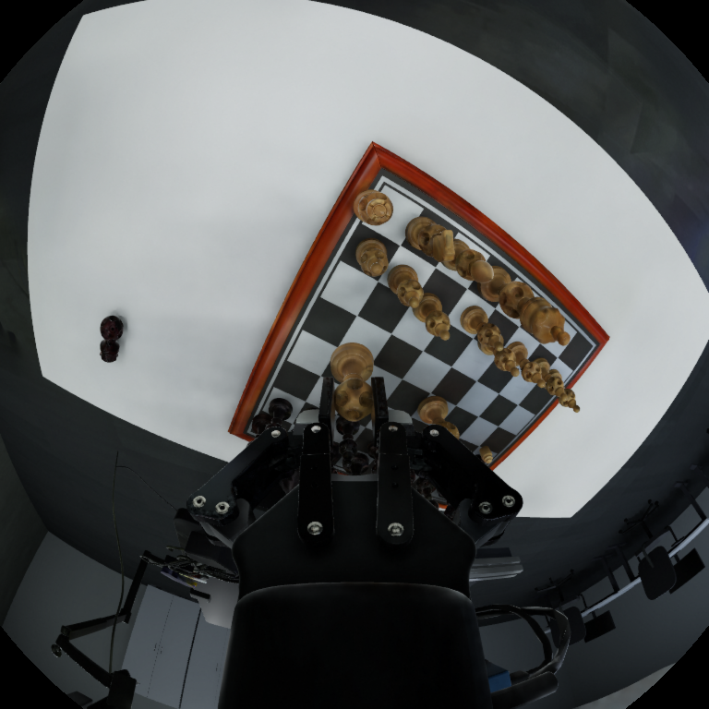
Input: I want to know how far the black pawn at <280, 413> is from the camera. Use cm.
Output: About 32.7 cm
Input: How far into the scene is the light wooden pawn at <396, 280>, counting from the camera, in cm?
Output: About 26.4 cm
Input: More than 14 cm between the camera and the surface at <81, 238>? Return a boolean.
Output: True
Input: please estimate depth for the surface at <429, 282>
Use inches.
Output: About 10.9 in
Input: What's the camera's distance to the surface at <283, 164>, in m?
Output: About 0.239 m
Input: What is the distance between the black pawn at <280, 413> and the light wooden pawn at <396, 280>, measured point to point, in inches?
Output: About 7.4 in
